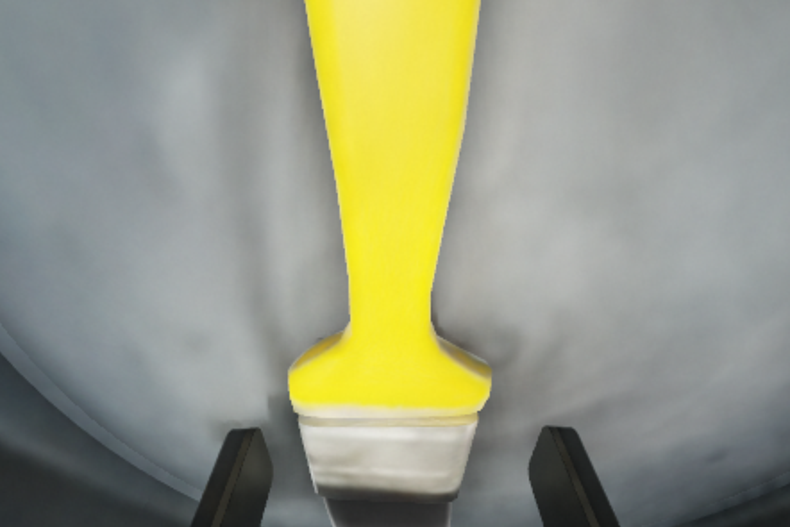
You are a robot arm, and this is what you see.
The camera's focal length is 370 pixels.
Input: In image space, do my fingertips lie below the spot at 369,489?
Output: No.
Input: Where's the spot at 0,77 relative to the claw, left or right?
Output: Left.
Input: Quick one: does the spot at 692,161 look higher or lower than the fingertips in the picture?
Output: Higher.
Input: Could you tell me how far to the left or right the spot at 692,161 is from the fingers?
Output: 5.4 cm right.
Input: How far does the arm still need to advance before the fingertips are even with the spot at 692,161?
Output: 0.8 cm.
